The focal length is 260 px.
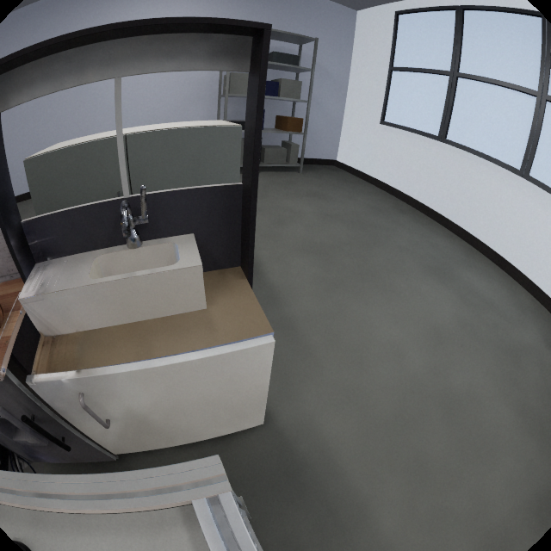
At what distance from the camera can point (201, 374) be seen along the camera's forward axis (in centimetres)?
40.6

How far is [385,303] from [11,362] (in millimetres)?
1505

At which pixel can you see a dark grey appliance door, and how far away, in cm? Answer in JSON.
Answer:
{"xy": [55, 442], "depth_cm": 31.0}

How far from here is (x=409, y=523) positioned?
0.41 m

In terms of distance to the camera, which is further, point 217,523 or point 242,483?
point 242,483

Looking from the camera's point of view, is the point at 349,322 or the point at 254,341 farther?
the point at 349,322

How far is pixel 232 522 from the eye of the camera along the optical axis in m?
0.15

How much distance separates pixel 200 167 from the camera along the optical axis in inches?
35.60

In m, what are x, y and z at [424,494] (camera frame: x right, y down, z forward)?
(0.454, 0.666, 0.484)

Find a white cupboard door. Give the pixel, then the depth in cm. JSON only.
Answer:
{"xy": [103, 399], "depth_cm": 35.2}

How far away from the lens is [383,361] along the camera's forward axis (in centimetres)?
91.6

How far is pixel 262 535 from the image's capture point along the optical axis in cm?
41.5

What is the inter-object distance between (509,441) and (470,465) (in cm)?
26.0

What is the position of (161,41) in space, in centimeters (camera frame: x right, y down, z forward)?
(-17.6, -36.0, 25.1)

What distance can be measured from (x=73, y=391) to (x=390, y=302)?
4.225ft

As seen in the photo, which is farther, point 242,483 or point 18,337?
point 242,483

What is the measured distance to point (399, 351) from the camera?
957 millimetres

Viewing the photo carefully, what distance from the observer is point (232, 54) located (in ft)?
1.01

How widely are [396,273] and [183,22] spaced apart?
4.982ft
